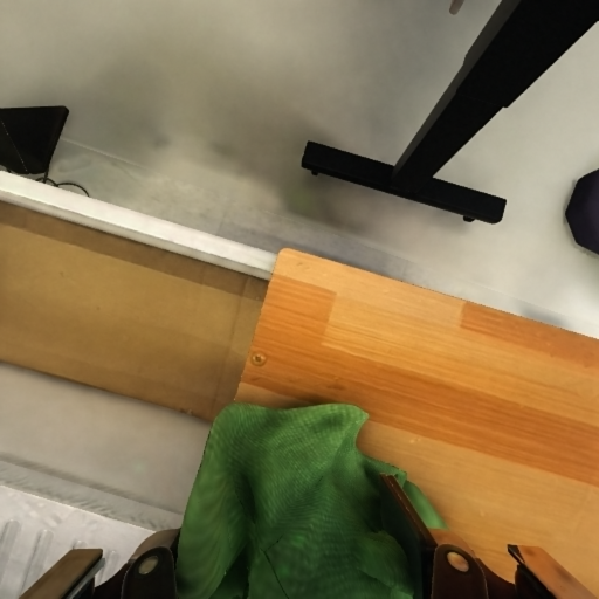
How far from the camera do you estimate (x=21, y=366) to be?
0.21 metres

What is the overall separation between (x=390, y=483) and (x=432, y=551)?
2.8 cm

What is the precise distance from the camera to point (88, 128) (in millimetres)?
698

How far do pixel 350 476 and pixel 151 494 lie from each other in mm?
124

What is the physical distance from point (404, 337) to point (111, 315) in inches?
9.78

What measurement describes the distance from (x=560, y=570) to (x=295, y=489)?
0.245 feet

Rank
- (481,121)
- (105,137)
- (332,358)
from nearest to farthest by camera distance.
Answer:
1. (332,358)
2. (481,121)
3. (105,137)

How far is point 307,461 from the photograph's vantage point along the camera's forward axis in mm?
87

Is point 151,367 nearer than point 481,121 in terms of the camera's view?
Yes

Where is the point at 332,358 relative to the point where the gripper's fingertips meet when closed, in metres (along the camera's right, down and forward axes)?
(0.016, -0.064, 0.003)

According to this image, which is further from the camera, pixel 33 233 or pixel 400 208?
pixel 400 208

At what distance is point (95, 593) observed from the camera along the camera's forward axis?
2.37 inches

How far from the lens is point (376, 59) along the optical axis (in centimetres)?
72.1

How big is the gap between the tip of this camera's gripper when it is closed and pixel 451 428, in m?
0.08

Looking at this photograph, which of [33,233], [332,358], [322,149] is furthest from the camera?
[322,149]

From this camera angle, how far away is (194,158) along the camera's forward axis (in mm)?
700

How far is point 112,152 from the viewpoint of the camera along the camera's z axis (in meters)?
0.70

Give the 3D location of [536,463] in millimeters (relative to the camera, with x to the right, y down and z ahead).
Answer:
(127, 88, 116)

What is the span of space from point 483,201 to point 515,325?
2.268 feet

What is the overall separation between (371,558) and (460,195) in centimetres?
77.8

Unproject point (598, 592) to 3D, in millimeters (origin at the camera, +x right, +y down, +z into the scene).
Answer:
(157, 154, 114)

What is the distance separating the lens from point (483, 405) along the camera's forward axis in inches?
4.60

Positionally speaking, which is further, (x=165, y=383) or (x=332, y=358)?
(x=165, y=383)

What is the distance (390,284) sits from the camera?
0.12 m

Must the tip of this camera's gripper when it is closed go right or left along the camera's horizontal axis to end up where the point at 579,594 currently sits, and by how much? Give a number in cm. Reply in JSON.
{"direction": "right", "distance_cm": 6.6}

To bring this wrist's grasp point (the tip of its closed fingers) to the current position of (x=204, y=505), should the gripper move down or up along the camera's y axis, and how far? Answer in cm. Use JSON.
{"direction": "up", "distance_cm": 2.9}

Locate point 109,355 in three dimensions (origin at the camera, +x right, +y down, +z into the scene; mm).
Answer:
(-183, 54, 209)
